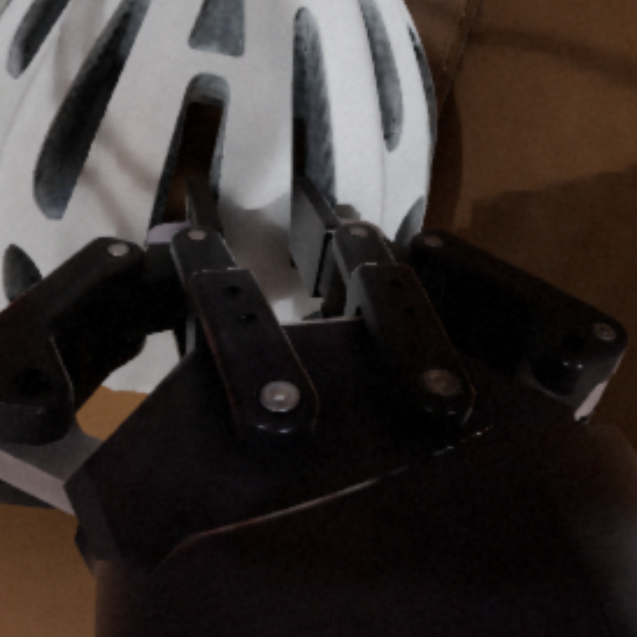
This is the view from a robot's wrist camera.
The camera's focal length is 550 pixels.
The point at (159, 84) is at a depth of 13.8 cm.
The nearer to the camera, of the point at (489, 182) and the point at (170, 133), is the point at (170, 133).
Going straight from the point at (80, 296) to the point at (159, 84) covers 7.6 cm.
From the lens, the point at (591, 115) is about 18.4 cm away.
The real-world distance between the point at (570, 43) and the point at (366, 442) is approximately 19.8 cm.
